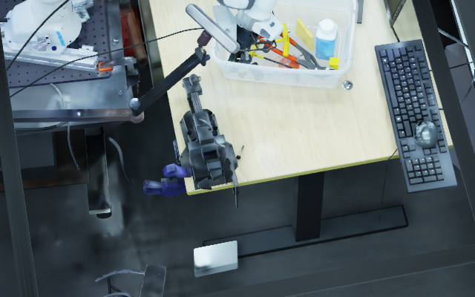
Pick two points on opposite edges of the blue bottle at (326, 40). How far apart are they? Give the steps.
Actual size ≈ 5.9 cm
Opposite edges: (316, 40), (336, 41)
Size in pixels = √((336 - 316)² + (41 - 40)²) = 20 px
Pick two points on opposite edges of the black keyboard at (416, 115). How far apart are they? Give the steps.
Actual size ≈ 13.9 cm
Opposite edges: (391, 121), (439, 110)
Size in pixels = √((439 - 391)² + (121 - 110)²) = 49 px
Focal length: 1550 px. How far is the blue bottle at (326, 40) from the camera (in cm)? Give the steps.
Distance = focal length · actual size / size in pixels = 1550 · 5.9 / 20 = 457.2 cm
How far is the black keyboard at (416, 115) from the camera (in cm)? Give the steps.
Distance = focal length · actual size / size in pixels = 1550 · 13.9 / 49 = 439.7 cm
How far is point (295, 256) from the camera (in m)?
5.015
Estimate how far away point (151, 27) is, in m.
5.198
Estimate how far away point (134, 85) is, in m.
4.617
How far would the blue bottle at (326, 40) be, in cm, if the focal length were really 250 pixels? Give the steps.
Distance = focal length · actual size / size in pixels = 250 · 5.9 / 20 = 73.8 cm
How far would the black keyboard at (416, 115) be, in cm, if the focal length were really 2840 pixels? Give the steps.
Distance = focal length · actual size / size in pixels = 2840 · 13.9 / 49 = 805.6 cm
